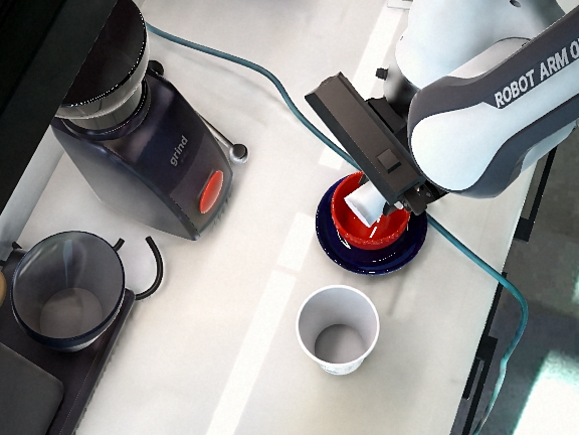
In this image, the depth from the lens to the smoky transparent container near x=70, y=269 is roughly 101.6cm.
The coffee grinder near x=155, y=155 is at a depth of 93.2cm.
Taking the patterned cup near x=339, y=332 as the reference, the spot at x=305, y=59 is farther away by 15.3cm.
